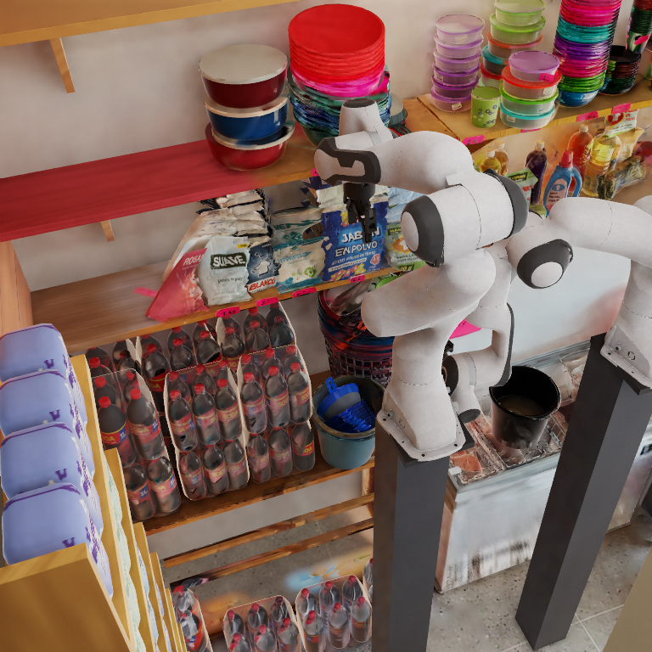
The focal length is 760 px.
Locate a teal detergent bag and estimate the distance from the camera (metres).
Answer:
(286, 227), 2.158 metres

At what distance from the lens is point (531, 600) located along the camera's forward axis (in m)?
2.785

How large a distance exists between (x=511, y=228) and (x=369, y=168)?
0.296 m

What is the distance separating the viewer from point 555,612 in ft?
8.896

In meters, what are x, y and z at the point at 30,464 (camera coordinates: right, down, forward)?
(-0.404, 0.189, 1.032)

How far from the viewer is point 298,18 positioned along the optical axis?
6.036ft

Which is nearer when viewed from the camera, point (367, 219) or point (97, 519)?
point (97, 519)

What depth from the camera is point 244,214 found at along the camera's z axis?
2.087 m

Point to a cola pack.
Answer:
[207, 395]

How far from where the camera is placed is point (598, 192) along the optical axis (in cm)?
242.7

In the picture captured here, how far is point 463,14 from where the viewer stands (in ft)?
6.764

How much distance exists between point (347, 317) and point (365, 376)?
297 millimetres

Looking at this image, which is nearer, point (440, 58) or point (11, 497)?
point (11, 497)

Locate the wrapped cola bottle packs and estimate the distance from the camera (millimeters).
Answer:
(279, 399), 2229 millimeters

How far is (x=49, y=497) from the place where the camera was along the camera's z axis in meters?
0.990

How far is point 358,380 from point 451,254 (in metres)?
1.240

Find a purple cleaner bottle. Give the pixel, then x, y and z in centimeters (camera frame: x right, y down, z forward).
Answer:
[538,157], at (64.5, -51.1, 229.5)

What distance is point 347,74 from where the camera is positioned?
1772mm

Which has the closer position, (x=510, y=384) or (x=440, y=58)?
(x=440, y=58)

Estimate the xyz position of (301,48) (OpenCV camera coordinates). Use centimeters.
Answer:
(-5.6, -64.7, 176.5)

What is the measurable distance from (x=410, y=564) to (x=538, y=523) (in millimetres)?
1043
